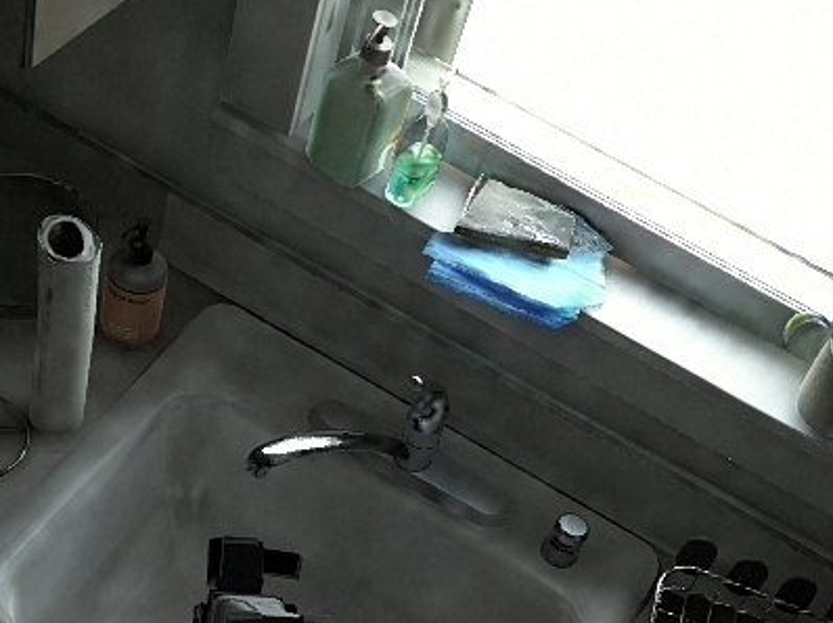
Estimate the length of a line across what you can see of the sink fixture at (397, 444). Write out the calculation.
Real span ≈ 25.2 cm
Edges: (320, 401), (508, 505)
Apparent span = sqrt((508 - 320)^2 + (505 - 401)^2) = 215 px
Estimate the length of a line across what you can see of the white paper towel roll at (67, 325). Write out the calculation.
Real span ≈ 5.4 cm
Edges: (38, 324), (93, 327)
Apparent span = sqrt((93 - 38)^2 + (327 - 324)^2) = 55 px
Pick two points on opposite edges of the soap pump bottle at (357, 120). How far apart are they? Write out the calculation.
Real span ≈ 9.5 cm
Edges: (316, 106), (399, 134)
Apparent span = sqrt((399 - 316)^2 + (134 - 106)^2) = 88 px
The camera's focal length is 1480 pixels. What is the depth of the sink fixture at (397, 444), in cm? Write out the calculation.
Depth = focal length * real span / apparent span = 1480 * 25.2 / 215 = 173.5 cm
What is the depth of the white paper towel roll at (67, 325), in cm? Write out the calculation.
Depth = focal length * real span / apparent span = 1480 * 5.4 / 55 = 145.3 cm
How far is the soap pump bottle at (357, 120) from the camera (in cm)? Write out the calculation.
Depth = focal length * real span / apparent span = 1480 * 9.5 / 88 = 159.8 cm
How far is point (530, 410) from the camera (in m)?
1.743
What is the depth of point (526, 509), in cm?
173.4
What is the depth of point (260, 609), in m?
1.288
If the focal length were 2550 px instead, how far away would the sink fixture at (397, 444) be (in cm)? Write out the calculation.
Depth = focal length * real span / apparent span = 2550 * 25.2 / 215 = 298.9 cm
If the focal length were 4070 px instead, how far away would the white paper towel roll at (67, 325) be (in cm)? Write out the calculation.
Depth = focal length * real span / apparent span = 4070 * 5.4 / 55 = 399.6 cm
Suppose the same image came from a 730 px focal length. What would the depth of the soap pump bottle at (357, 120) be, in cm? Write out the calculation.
Depth = focal length * real span / apparent span = 730 * 9.5 / 88 = 78.8 cm
